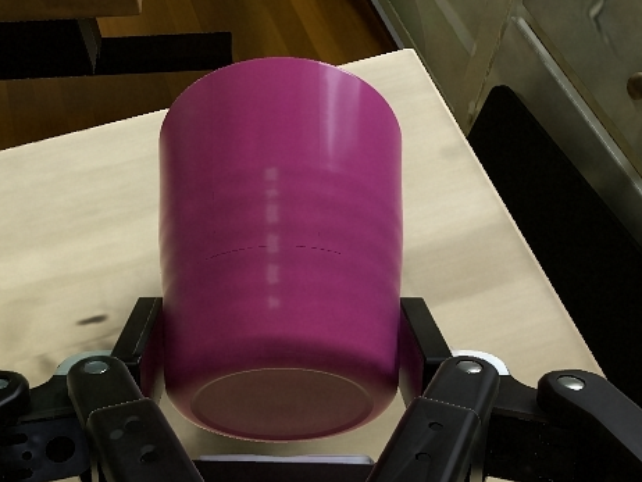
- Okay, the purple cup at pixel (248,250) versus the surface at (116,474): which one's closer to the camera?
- the surface at (116,474)
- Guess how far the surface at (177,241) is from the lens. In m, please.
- ~0.171 metres
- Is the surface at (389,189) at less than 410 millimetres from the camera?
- yep
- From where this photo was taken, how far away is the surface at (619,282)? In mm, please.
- ~742 millimetres
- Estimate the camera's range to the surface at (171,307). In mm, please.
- ~165 millimetres
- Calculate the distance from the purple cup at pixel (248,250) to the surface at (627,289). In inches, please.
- ~26.2 inches
